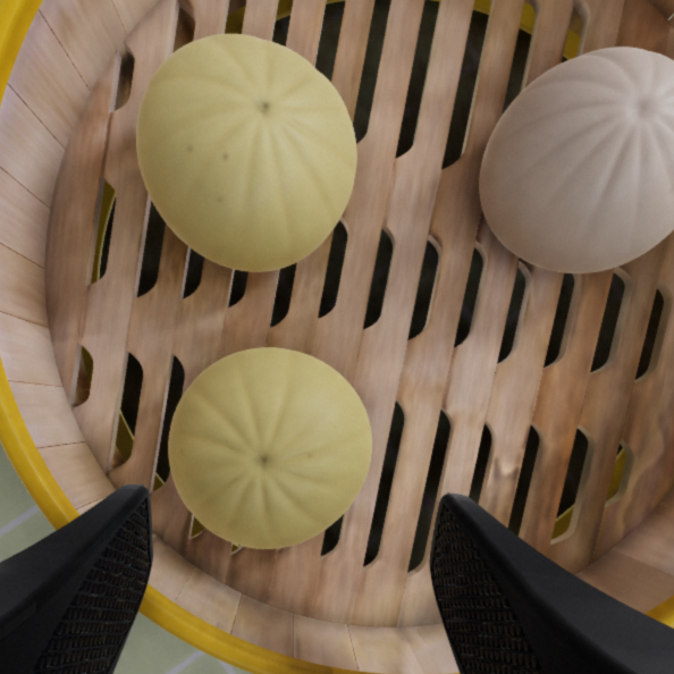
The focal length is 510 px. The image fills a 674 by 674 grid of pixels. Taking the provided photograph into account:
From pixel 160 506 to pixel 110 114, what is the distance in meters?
0.12

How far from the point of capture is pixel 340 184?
0.454 feet

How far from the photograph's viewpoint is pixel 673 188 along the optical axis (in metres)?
0.14

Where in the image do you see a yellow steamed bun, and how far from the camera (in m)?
(230, 435), 0.117 m

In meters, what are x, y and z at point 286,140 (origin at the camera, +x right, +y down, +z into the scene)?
(-0.013, -0.039, 0.126)

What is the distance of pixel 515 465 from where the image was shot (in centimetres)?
15.6

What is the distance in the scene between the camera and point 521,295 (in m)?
0.19

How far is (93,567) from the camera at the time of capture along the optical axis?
78mm

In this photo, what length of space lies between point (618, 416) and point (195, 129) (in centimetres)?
14.1

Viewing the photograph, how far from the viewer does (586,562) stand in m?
0.15

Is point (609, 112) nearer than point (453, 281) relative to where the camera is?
Yes

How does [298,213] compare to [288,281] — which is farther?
[288,281]

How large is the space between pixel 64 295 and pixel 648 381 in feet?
0.58

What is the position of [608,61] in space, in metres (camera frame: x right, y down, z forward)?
(0.059, -0.056, 0.141)

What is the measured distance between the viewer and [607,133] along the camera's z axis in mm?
135

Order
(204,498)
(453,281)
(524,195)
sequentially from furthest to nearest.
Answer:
1. (453,281)
2. (524,195)
3. (204,498)

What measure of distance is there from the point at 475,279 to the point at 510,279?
2.8 cm

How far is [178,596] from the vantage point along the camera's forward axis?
0.383 feet
